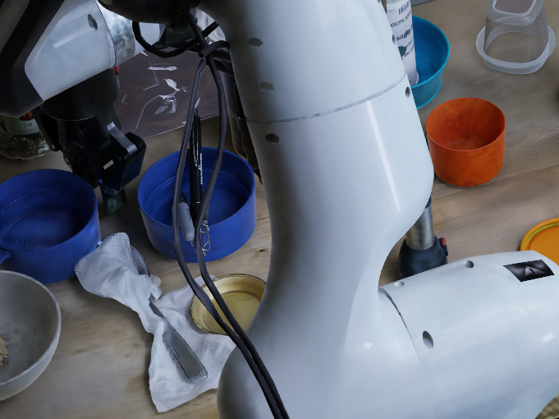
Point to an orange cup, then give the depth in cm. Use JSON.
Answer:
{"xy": [463, 154], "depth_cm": 217.1}

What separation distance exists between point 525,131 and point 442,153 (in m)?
0.11

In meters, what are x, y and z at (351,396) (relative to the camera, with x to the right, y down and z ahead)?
(0.046, 0.119, 1.553)

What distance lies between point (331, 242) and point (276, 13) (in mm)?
150

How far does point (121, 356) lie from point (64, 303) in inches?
3.49

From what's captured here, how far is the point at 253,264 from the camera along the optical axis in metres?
2.17

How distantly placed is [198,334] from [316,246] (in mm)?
574

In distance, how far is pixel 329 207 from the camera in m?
1.53

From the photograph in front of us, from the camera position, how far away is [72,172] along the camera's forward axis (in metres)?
2.22

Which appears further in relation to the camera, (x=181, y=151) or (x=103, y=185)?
(x=103, y=185)

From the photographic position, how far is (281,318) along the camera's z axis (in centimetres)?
156.2

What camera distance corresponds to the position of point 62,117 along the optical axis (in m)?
2.12

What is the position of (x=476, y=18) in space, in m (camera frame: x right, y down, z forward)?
(0.193, -0.187, 2.378)

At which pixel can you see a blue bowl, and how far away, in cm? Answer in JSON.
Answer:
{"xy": [36, 223], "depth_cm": 223.0}

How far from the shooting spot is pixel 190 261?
2172 millimetres

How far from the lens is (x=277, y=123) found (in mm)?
1526

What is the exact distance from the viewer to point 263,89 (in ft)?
5.02

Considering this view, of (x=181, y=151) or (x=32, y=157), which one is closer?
(x=181, y=151)
